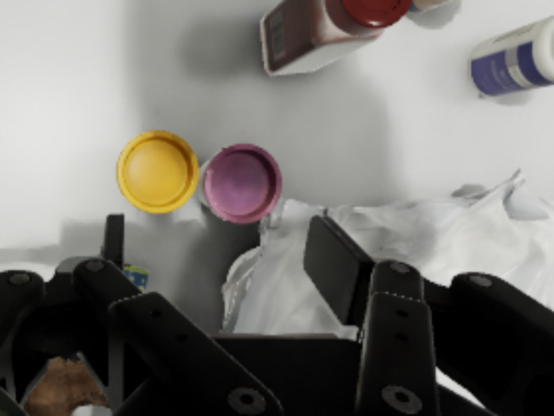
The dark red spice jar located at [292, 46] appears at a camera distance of 12.1in.
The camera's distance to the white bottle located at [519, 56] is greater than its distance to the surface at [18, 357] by 11.1in.
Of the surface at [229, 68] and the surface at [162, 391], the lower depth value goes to the surface at [162, 391].
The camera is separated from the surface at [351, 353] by 4.0in.
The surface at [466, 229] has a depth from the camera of 15.2in.
